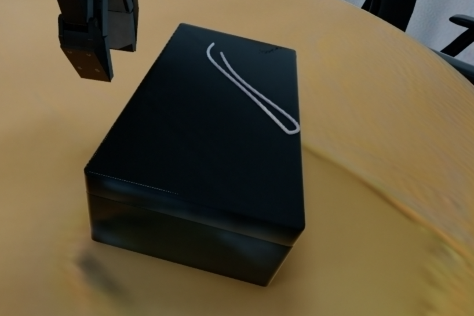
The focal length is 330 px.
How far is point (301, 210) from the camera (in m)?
0.206
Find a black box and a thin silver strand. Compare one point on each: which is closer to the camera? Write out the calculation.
Black box: pixel (172, 198), depth ≈ 19.9 cm
Thin silver strand: pixel (211, 59), depth ≈ 32.8 cm
Depths: 19.9 < 32.8
Closer: black box
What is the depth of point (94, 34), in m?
0.231
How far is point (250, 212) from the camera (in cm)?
19.8
